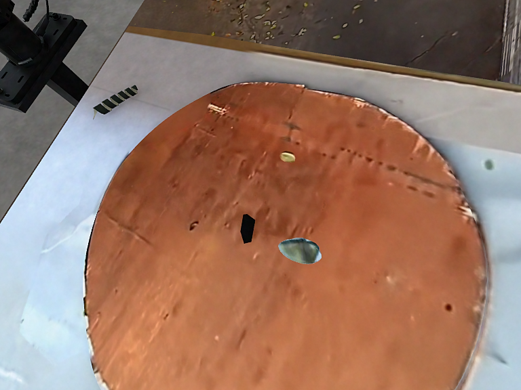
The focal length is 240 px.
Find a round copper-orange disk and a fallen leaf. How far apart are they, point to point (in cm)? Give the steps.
Round copper-orange disk: at (418, 302), depth ≈ 25.7 cm
Fallen leaf: at (306, 255), depth ≈ 28.6 cm
Gap in the image plane ≈ 12.1 cm
Depth gap = 28.6 - 25.7 = 2.9 cm
Total distance = sqrt(gap in the image plane^2 + depth gap^2) = sqrt(12.1^2 + 2.9^2) = 12.4 cm
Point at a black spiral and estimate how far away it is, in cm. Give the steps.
Pixel: (133, 91)
Edge pixels: (94, 113), (136, 88)
Size in pixels = sqrt((136 - 94)^2 + (113 - 88)^2) = 49 px
Physical size ≈ 8.3 cm
Distance = focal length * physical size / size in pixels = 240 * 8.3 / 49 = 40.7 cm
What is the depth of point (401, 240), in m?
0.279
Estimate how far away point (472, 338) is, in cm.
24.2
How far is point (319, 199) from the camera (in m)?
0.306
